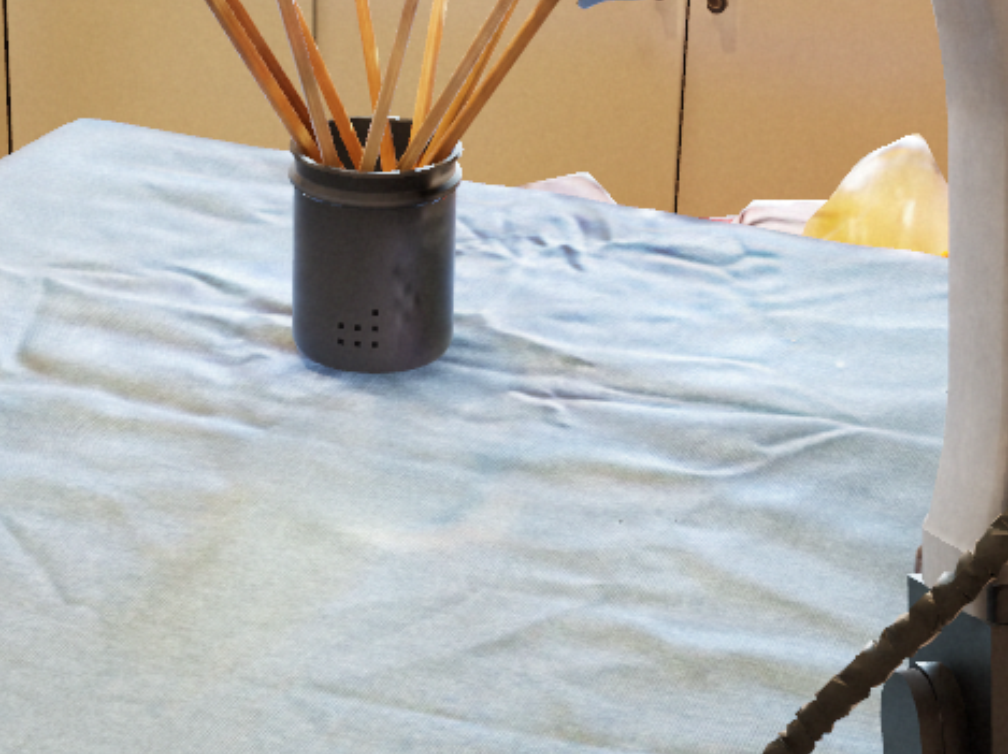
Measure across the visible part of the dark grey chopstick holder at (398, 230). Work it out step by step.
Real span ≈ 7.6 cm
Opposite edges: (292, 243), (455, 252)
Span in the image = sqrt((455 - 292)^2 + (252 - 243)^2) = 163 px
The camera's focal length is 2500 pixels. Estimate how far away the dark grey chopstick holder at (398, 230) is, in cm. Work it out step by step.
Distance = focal length * real span / span in the image = 2500 * 7.6 / 163 = 116.6 cm
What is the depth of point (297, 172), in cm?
116.0
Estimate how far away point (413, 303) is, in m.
1.16
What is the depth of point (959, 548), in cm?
67.7
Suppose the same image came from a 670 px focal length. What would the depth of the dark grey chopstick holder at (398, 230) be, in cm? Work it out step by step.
Distance = focal length * real span / span in the image = 670 * 7.6 / 163 = 31.2 cm
